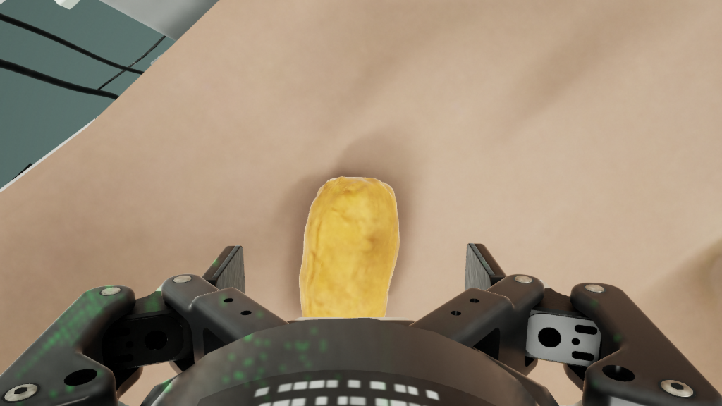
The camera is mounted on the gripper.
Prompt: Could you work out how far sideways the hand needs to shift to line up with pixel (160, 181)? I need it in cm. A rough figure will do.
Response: Left: 11 cm.

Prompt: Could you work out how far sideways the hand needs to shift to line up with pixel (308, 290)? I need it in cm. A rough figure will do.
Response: Left: 2 cm.

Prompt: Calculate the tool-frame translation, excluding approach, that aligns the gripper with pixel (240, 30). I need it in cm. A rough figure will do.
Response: Left: 6 cm; up: 9 cm.

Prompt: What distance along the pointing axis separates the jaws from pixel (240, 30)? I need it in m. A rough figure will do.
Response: Approximately 0.08 m.

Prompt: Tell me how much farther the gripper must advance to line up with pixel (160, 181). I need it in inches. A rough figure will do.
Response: Approximately 3 in.

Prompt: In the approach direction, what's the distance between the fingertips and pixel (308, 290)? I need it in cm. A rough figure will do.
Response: Approximately 3 cm.

